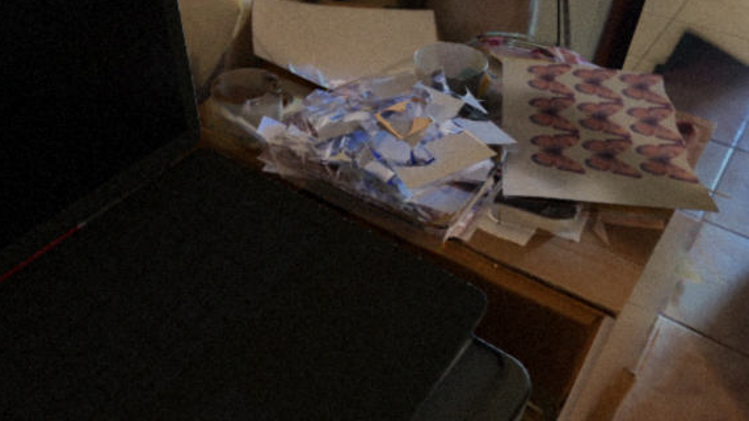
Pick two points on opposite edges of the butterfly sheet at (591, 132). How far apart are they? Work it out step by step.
Real size ≈ 15.9 cm
Edge pixels: (502, 125), (684, 140)
Apparent size = √((684 − 502)² + (140 − 125)²) = 183 px
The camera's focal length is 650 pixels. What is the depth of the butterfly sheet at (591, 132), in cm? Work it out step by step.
Distance from the camera = focal length × real size / apparent size = 650 × 15.9 / 183 = 56.5 cm
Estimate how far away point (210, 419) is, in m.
0.33
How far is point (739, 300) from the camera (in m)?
1.60
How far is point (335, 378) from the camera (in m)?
0.35
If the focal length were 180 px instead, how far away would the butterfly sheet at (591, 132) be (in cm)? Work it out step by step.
Distance from the camera = focal length × real size / apparent size = 180 × 15.9 / 183 = 15.6 cm
